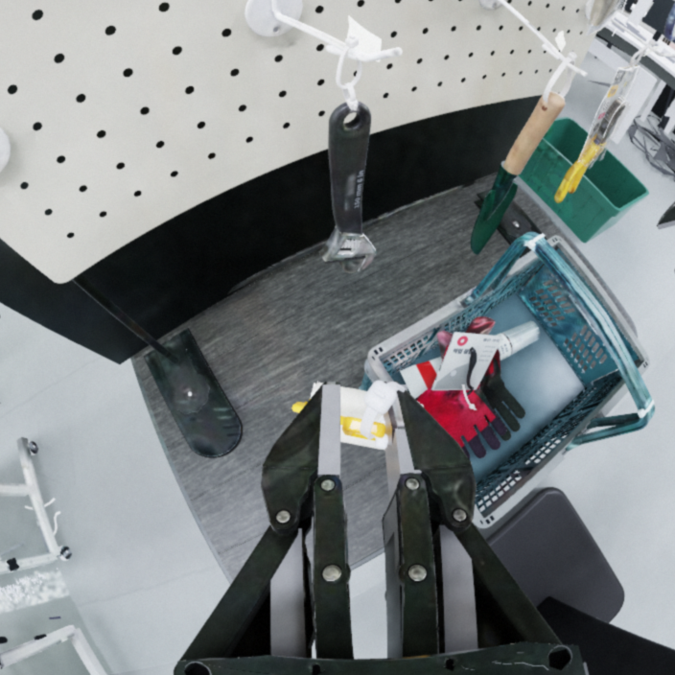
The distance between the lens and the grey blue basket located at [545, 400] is 18 inches.
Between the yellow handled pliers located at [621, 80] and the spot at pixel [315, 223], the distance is 17 inches.
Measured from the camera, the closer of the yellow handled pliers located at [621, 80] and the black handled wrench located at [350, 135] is the black handled wrench.
